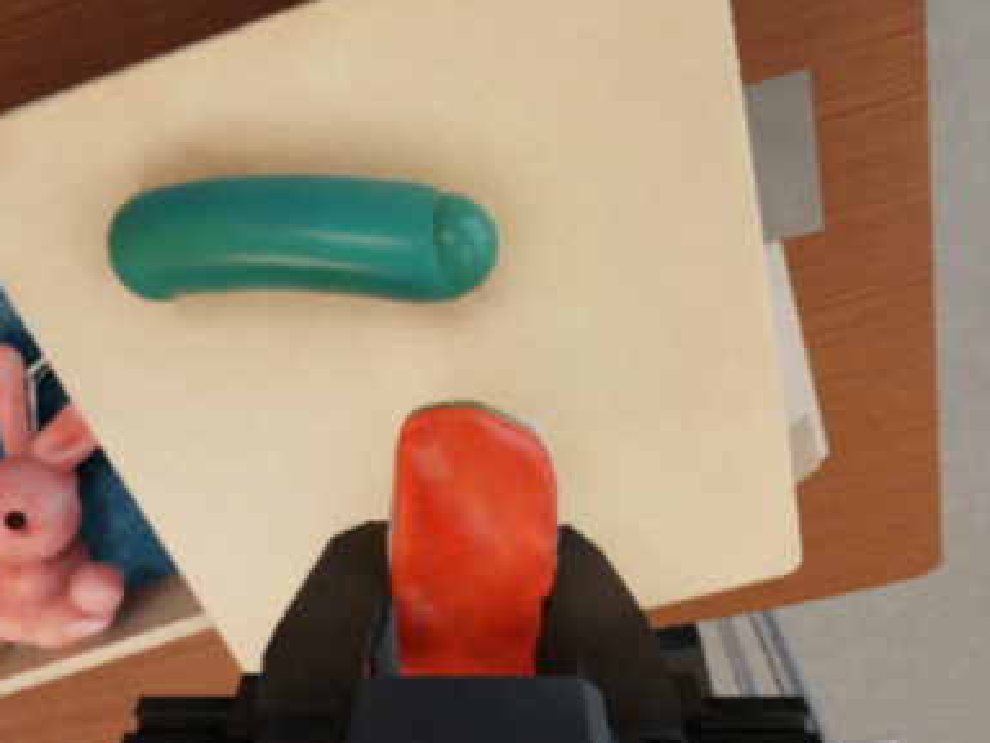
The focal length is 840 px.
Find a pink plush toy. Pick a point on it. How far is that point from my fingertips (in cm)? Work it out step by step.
Where the fingertips would meet: pixel (471, 560), depth ≈ 16.2 cm
Pink plush toy: pixel (24, 519), depth ≈ 22.1 cm
Ahead = object depth - fingertip depth = 22.1 - 16.2 = 5.9 cm
Right of the fingertips ≈ -11.8 cm
Down from the fingertips ≈ -0.3 cm
Straight-line distance = √(ahead² + right² + down²) = √(5.9² + (-11.8)² + (-0.3)²) = 13.2 cm
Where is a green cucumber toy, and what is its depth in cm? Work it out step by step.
Location: (375, 243)
Edge pixels: (106, 235), (500, 240)
Apparent size = √((500 - 106)² + (240 - 235)²) = 394 px
Real size ≈ 6.9 cm
Depth = focal length × real size / apparent size = 840 × 6.9 / 394 = 14.7 cm
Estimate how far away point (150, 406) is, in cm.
18.4
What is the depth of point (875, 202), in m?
0.262
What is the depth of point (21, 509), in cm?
22.1
